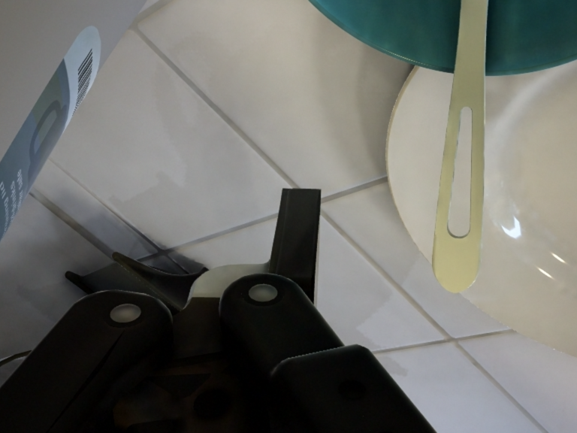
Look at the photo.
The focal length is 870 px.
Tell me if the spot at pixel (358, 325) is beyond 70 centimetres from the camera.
no
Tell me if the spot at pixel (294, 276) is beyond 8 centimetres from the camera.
yes
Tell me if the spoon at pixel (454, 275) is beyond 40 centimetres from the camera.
no
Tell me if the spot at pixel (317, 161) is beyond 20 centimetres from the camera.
yes
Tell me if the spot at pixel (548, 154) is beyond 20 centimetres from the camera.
yes
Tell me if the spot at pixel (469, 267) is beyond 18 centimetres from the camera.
yes
